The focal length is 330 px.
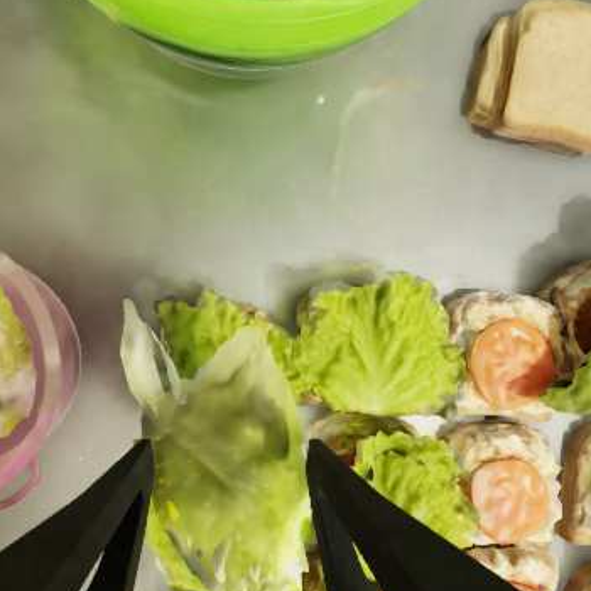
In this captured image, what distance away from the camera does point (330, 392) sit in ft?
0.723

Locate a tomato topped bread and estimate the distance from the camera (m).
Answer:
(475, 446), 0.255 m

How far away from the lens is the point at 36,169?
0.778 feet

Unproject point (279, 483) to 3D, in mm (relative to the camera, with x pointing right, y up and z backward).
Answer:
(-8, -75, -122)

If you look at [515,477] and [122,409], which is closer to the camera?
[122,409]

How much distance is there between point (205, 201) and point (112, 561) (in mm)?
237

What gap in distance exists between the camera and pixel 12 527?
0.198 metres

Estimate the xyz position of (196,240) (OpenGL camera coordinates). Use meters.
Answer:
(-0.081, 0.038, -0.256)

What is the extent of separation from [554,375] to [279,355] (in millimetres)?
201

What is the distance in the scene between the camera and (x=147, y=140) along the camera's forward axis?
0.257 m

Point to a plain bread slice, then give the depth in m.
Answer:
(585, 75), 0.307 m

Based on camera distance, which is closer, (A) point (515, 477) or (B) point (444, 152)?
(A) point (515, 477)

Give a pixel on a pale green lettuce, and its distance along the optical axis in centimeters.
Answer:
(252, 529), 12.3 centimeters

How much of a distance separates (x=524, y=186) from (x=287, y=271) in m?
0.199

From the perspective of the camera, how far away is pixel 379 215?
0.288 meters

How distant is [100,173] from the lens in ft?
0.810

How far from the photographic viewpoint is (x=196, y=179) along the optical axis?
0.858ft

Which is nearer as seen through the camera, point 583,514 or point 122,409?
point 122,409

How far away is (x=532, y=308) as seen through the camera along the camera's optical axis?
28.0 centimetres

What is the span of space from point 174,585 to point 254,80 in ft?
1.207
